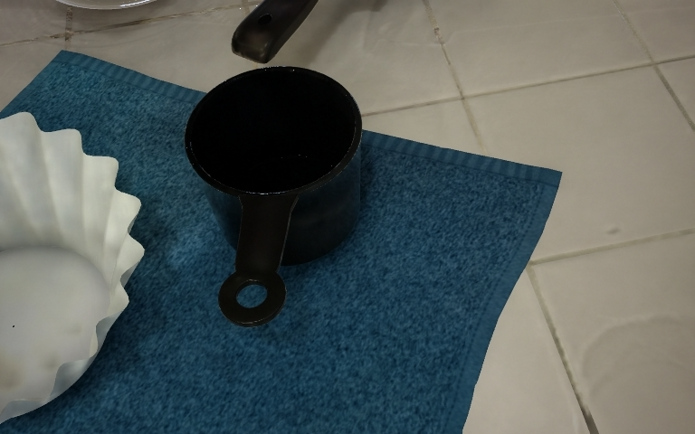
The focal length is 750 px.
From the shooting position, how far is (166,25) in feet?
1.54

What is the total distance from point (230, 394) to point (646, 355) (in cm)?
18.0

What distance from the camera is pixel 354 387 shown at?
31.9 cm

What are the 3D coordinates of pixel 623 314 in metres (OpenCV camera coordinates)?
(0.123, 0.043, 0.333)

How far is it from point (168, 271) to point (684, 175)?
261 millimetres

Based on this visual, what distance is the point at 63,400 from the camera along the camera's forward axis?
0.32 meters

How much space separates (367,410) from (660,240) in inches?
6.40

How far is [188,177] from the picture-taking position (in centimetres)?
39.3

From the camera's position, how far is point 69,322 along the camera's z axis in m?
0.34

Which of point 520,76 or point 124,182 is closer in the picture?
point 124,182

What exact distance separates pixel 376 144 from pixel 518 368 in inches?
5.62

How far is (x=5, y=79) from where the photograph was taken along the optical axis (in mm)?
448

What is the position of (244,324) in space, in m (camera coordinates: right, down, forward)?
(-0.037, 0.039, 0.269)

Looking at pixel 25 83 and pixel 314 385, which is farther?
pixel 25 83

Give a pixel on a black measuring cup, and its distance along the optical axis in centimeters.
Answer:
[294,190], 30.2 centimeters

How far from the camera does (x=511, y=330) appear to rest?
13.07 inches

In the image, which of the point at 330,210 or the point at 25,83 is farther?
the point at 25,83

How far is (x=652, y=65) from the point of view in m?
0.42
